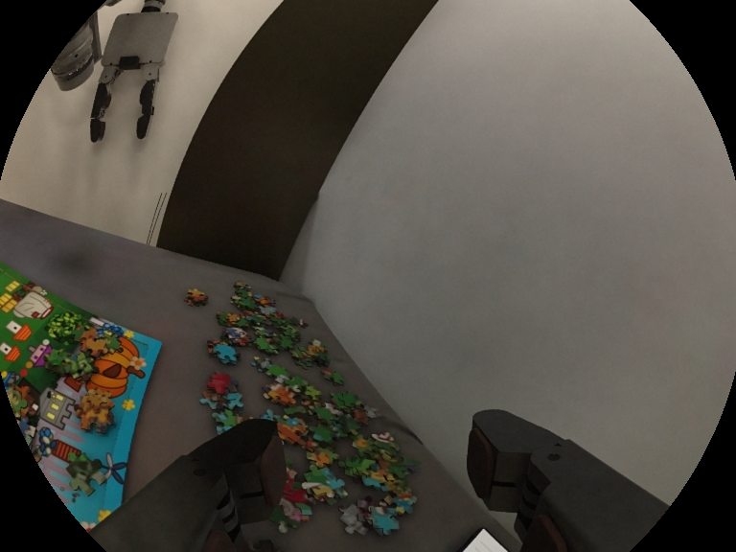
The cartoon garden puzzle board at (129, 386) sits 6 inches from the camera.
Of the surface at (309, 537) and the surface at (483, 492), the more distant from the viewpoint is the surface at (309, 537).
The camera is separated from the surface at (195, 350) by 10 inches.
